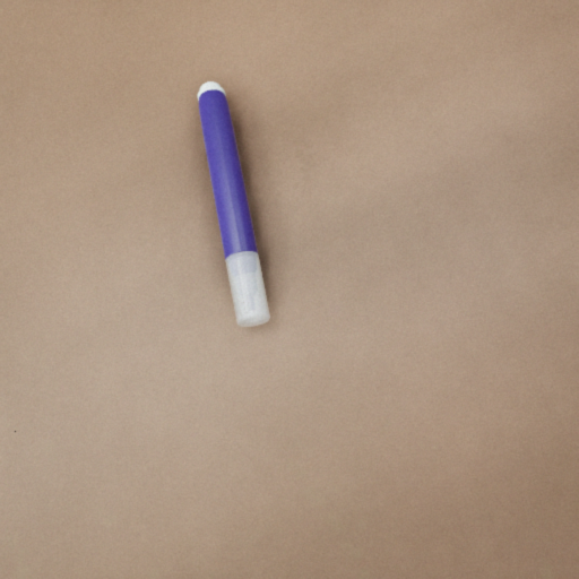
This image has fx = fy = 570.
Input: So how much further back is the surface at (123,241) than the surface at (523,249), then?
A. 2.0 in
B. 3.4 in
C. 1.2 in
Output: A. 2.0 in
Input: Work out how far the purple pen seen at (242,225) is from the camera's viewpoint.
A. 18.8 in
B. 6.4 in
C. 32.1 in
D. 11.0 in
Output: D. 11.0 in
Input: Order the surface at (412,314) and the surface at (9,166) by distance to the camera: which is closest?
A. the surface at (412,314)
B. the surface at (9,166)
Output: A. the surface at (412,314)
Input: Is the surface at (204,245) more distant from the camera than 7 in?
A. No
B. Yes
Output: B. Yes
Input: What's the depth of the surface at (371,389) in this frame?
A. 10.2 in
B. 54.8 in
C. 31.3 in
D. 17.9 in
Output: A. 10.2 in
